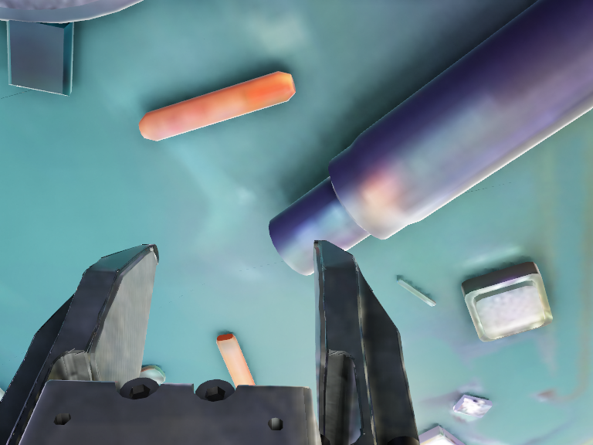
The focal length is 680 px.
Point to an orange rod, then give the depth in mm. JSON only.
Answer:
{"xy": [220, 101], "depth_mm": 195}

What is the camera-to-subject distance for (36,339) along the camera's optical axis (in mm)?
131

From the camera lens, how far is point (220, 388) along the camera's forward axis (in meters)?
0.090

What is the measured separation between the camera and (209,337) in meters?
0.269

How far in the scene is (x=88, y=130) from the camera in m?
0.209

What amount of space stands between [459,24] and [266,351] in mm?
149

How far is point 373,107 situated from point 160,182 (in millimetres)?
73

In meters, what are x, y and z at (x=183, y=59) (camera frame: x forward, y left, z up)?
(0.195, 0.033, 0.047)

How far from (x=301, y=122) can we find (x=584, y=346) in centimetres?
15.7

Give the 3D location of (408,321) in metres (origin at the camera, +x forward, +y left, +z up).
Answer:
(0.265, -0.044, -0.039)

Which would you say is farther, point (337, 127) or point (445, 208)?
point (445, 208)

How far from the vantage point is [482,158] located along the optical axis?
0.592 ft

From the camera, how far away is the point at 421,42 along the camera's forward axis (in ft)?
0.634

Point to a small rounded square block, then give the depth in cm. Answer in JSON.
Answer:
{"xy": [510, 295], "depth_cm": 24.5}

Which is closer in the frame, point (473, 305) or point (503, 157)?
point (503, 157)

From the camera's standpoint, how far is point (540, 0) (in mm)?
174

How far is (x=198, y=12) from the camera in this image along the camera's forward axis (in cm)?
18.7

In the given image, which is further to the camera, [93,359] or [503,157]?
[503,157]

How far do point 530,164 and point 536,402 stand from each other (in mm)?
130
